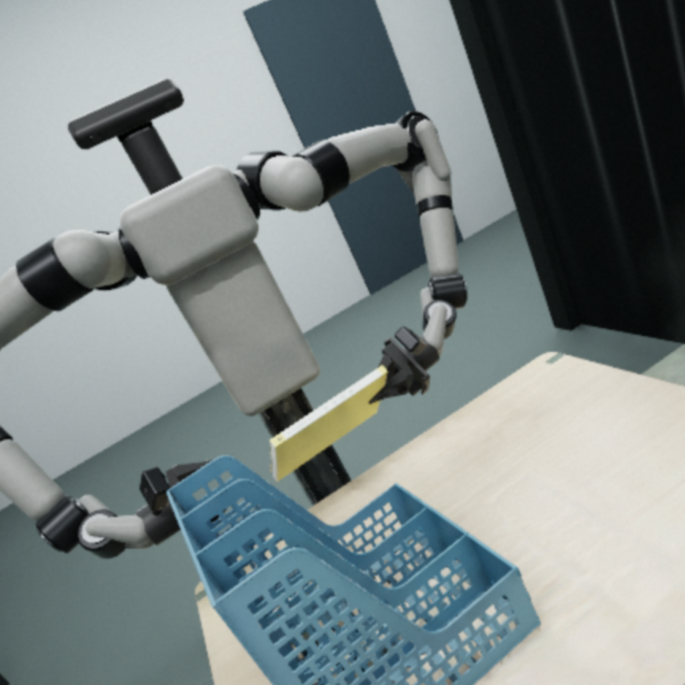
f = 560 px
the surface at (652, 474) vs the surface at (674, 181) farther - the surface at (674, 181)
the surface at (211, 344) depth (from camera) - 97.6 centimeters
spatial distance the surface at (531, 562) to the surface at (211, 344) - 60.8 centimeters
